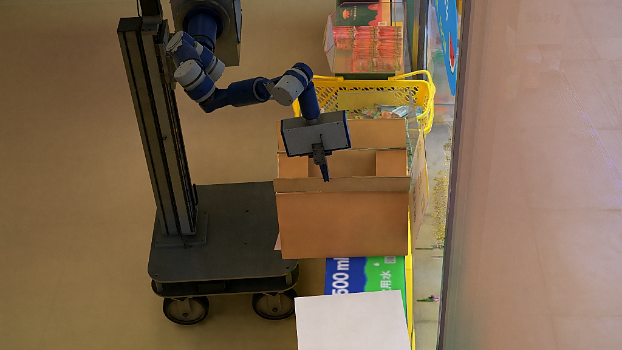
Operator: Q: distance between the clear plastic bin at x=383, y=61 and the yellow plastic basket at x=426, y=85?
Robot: 0.18 metres
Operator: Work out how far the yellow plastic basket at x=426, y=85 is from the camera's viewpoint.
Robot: 3.08 metres
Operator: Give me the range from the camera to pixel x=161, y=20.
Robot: 2.69 metres
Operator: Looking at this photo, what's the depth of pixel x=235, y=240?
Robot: 3.25 metres
